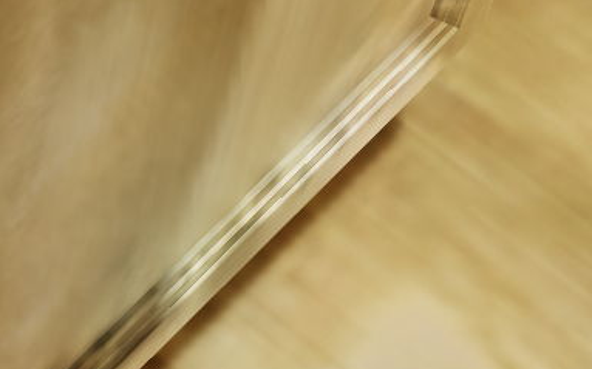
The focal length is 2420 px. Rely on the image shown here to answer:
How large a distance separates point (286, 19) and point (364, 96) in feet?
0.535

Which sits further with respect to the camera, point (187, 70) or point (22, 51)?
point (187, 70)

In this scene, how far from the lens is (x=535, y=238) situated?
1.218 meters

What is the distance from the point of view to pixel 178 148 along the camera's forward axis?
2.881 feet

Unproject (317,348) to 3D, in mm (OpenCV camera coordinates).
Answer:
(10, 79, 1162)

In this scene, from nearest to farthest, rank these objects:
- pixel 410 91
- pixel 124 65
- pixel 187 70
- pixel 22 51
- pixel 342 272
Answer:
1. pixel 22 51
2. pixel 124 65
3. pixel 187 70
4. pixel 410 91
5. pixel 342 272

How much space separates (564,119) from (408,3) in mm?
258

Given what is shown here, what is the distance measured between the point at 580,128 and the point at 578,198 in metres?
0.043

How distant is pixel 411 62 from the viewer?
106.6 cm

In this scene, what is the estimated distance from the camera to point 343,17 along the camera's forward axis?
95.2 cm

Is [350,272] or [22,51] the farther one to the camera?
[350,272]

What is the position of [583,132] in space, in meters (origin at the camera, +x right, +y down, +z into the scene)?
(0.149, -0.027, 1.259)

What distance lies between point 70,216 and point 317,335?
14.14 inches

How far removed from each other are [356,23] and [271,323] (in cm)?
23.5

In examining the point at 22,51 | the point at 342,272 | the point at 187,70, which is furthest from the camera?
the point at 342,272

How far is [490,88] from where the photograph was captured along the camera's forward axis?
126.4cm

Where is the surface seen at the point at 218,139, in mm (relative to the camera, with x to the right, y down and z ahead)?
(-29, -17, 915)

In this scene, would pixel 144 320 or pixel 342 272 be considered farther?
pixel 342 272

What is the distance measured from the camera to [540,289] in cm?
120.2

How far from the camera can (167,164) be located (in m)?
0.879

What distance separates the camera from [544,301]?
1.199 meters

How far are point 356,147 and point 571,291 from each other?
19.0 centimetres

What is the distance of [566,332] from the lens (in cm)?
119.1
